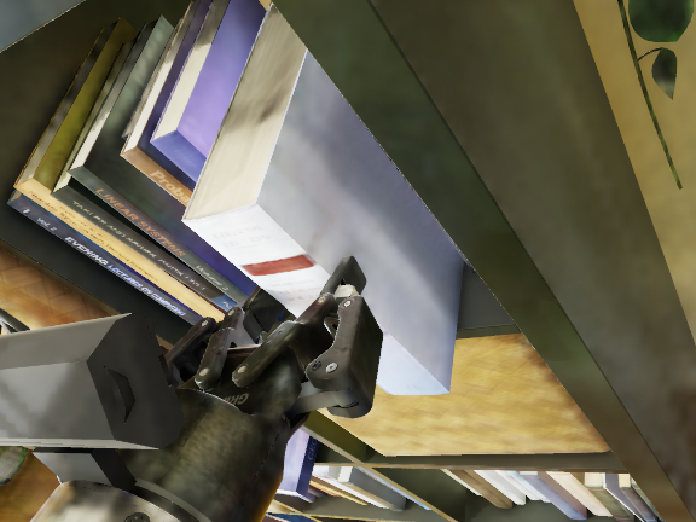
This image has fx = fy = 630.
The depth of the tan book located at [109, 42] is fifty-four centimetres.
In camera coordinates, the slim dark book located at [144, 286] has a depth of fifty-eight centimetres.
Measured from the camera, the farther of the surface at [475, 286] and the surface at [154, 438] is the surface at [475, 286].
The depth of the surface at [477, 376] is sixty centimetres.
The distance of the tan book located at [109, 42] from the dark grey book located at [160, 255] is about nineteen centimetres.
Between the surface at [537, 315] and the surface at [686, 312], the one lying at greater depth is the surface at [686, 312].
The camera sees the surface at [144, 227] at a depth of fifty centimetres.
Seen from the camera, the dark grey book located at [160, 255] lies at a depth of fifty-two centimetres.
